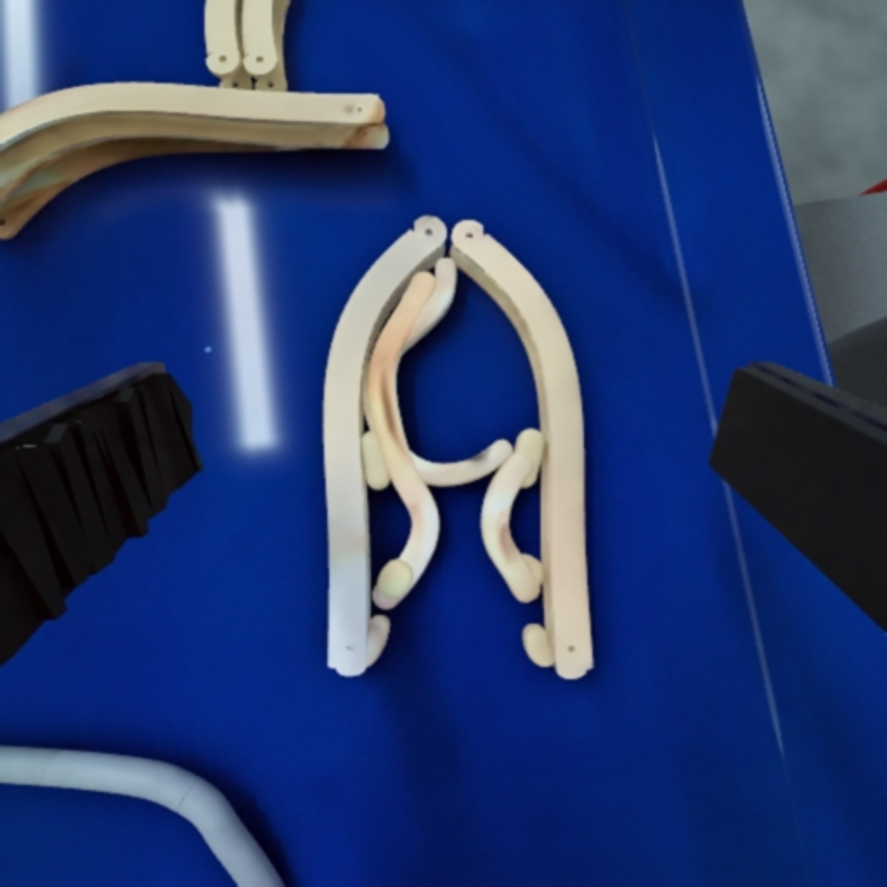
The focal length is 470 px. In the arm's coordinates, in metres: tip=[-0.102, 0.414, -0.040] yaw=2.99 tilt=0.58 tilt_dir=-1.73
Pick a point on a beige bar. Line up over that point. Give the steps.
Beige bar: at (177, 111)
Where the gripper would land: (451, 451)
Gap right in the image ≈ -0.076 m
Gap up in the image ≈ 0.094 m
Image right, in the arm's axes = (cos(yaw), sin(yaw)) = (cos(2.99), sin(2.99)) = (-0.989, 0.151)
Image up, in the arm's axes = (-sin(yaw), cos(yaw)) = (-0.151, -0.989)
Move = gap right · image right + gap up · image up = -0.076 · (-0.989, 0.151) + 0.094 · (-0.151, -0.989) = (0.061, -0.104) m
Goal = tip + move = (-0.102, 0.414) + (0.061, -0.104) = (-0.041, 0.310) m
Length of the move = √(0.061² + (-0.104)²) = 0.121 m
Lined up already (within 0.02 m)? 0.121 ≥ 0.02, so no
